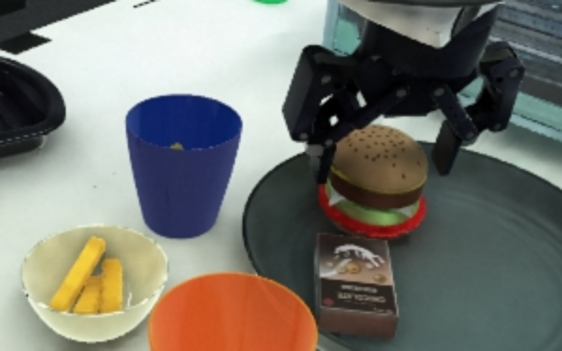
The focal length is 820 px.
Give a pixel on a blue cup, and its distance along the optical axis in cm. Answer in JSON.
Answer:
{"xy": [168, 175], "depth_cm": 52.6}

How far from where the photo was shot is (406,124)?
29.40 inches

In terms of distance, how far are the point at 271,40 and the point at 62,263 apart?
0.447 metres

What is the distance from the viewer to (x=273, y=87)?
786 millimetres

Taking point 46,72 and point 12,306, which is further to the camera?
point 46,72

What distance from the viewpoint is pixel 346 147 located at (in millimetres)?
561

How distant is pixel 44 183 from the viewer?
0.612 metres

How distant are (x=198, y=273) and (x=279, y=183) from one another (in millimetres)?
92

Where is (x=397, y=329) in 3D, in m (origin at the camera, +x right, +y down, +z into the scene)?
(0.070, 0.092, 0.504)

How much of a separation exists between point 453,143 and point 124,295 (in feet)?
0.778

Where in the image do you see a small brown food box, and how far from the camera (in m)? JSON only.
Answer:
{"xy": [344, 263], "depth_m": 0.523}

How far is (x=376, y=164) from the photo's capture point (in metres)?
0.547

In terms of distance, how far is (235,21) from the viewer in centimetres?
92.1

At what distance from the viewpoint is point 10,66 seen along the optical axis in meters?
0.708

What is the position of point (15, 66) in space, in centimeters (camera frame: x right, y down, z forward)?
(-22.9, -9.4, 70.5)

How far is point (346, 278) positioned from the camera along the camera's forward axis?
510 millimetres

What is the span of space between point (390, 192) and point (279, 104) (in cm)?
23.4
